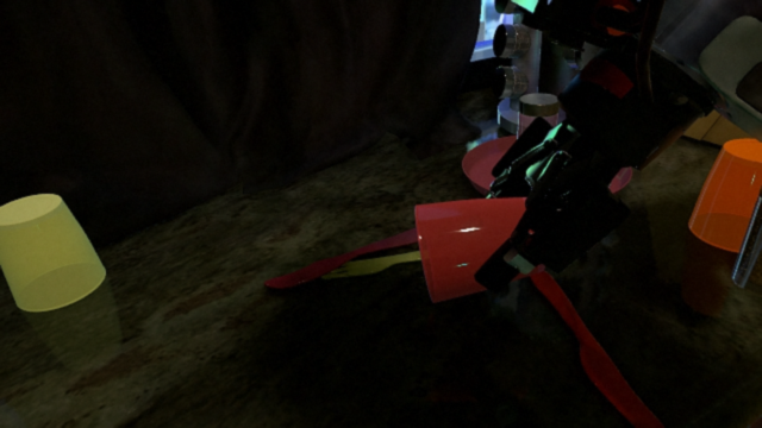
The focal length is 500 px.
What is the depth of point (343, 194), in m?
0.594
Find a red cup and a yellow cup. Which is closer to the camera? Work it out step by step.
Red cup: pixel (491, 222), depth: about 34.6 cm
Yellow cup: pixel (30, 231), depth: about 41.2 cm
Depths: 34.6 < 41.2
Closer: red cup
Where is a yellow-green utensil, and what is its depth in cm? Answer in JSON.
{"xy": [362, 266], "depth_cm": 45.5}
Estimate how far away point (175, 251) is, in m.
0.509
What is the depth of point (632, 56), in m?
0.287
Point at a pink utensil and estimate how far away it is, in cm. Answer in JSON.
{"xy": [298, 276], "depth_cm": 44.2}
